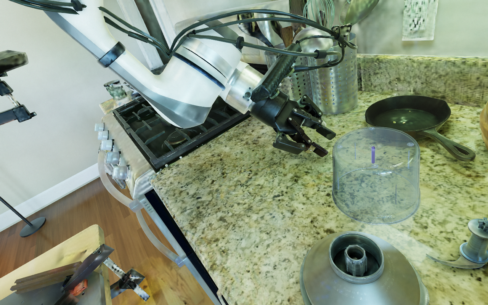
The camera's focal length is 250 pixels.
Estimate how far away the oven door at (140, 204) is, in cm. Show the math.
Physical span: about 8.1 cm
Opposite edges: (134, 212), (152, 192)
Span in pixels = sqrt((152 - 134)^2 + (212 - 192)^2) = 27 px
Depth = focal length * physical span / span in pixels = 250 * 8.1 / 27 = 75.0 cm
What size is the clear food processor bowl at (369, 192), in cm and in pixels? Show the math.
Physical span: about 15.7 cm
Opposite edges: (376, 126), (376, 224)
Span in pixels = 224 - 126 = 98 px
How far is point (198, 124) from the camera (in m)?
0.426
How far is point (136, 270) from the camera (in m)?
1.593
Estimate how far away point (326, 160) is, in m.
0.542
